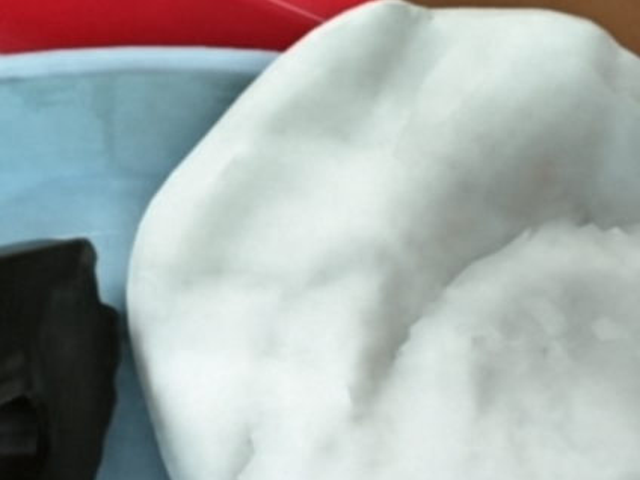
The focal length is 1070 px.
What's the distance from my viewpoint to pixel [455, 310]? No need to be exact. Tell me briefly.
0.08 m.
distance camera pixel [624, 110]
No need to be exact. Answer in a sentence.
It's about 0.07 m away.
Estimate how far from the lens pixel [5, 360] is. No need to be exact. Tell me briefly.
Around 0.07 m.
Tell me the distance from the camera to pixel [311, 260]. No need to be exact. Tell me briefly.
Looks like 0.08 m.
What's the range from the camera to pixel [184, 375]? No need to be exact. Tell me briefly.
About 0.09 m.
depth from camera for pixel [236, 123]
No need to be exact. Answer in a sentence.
It's roughly 0.08 m from the lens.
